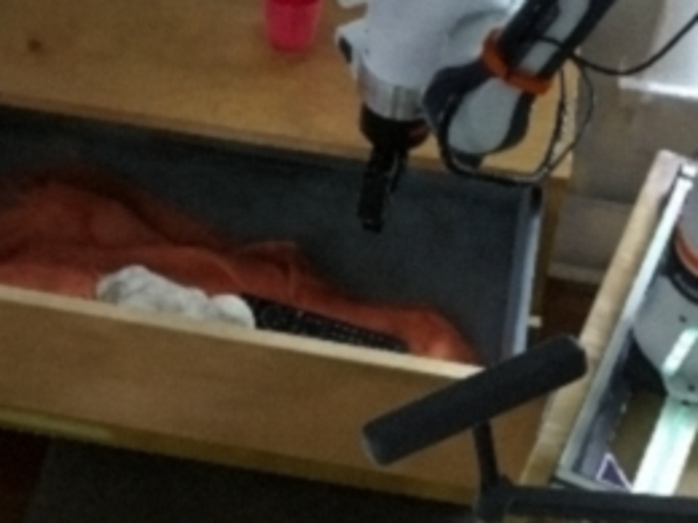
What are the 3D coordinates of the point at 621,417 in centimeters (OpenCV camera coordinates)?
(28.7, 16.5, 207.8)

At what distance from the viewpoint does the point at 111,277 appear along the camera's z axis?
2266 millimetres

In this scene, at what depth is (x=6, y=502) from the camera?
2.78 meters

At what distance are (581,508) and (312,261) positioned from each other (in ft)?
3.43

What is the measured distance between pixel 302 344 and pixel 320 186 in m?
0.43

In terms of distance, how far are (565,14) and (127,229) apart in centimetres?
88.4

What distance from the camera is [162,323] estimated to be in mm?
2121

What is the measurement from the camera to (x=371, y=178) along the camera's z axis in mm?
1964

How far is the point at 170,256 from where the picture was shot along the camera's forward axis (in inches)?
93.69

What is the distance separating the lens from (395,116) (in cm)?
192.2

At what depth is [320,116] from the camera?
228.0cm

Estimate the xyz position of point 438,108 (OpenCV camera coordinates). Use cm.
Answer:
(8.2, -13.9, 178.5)

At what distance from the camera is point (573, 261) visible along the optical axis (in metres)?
3.13

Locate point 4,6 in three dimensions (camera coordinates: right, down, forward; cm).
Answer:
(-41.9, -31.1, 235.4)

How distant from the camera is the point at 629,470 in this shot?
2035 millimetres
